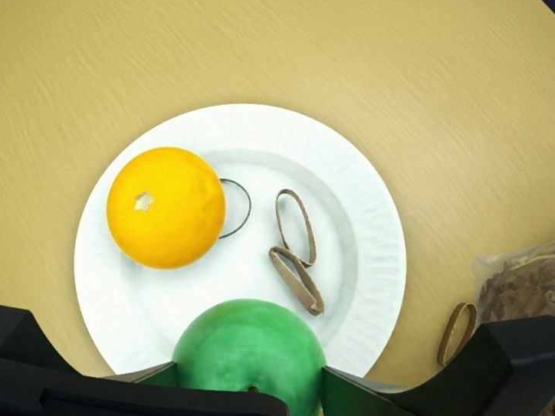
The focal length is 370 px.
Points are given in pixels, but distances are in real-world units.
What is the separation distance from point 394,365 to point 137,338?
0.183 meters

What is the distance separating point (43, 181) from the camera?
253 mm

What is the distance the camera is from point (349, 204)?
25.0 cm

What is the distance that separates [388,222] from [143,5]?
0.293 metres

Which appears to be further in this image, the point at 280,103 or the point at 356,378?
the point at 280,103

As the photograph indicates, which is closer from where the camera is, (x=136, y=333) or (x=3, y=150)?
(x=136, y=333)

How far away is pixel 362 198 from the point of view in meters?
0.249

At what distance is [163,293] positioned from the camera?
0.790 ft

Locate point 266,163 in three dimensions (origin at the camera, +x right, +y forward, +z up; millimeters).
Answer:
(-8, 264, 32)

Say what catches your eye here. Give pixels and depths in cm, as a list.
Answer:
- rubber band (310,299): 23.4 cm
- orange fruit (159,204): 19.0 cm

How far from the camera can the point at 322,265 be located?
10.01 inches

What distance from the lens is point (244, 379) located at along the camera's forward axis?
13.7 centimetres

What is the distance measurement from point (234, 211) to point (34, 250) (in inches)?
6.33

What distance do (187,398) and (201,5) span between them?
345mm

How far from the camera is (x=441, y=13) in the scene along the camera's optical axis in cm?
32.6

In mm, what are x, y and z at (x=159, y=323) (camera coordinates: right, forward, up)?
(-80, 235, -80)

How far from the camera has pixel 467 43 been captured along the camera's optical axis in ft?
1.049

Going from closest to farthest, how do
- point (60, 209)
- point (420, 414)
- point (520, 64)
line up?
point (420, 414), point (60, 209), point (520, 64)
